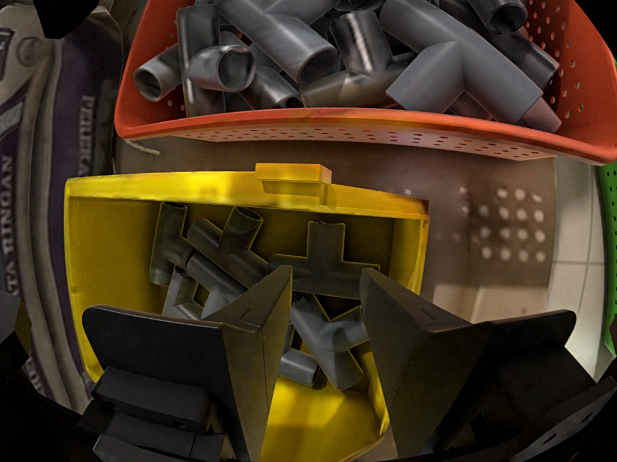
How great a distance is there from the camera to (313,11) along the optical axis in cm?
10.8

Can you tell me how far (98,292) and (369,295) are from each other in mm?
186

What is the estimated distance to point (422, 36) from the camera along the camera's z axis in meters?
0.09

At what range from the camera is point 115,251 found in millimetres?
175

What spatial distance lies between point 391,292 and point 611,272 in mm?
266

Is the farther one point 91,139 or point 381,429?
point 91,139

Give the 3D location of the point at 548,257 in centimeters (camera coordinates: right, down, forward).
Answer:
(15.2, 1.7, 13.1)

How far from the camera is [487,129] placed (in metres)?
0.07

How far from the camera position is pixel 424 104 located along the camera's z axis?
0.10 meters

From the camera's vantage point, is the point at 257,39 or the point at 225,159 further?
the point at 225,159

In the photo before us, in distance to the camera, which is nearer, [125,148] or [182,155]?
[182,155]

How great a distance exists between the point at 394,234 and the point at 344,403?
0.12m

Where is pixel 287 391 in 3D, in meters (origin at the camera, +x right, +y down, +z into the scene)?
(-0.014, 0.110, 0.169)

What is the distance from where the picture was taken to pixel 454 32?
8.1 centimetres

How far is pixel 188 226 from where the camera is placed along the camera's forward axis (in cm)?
20.7

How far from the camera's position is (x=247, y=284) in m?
0.17

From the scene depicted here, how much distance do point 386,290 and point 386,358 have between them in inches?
0.86

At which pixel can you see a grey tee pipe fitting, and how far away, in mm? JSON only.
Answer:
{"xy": [478, 71], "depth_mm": 81}
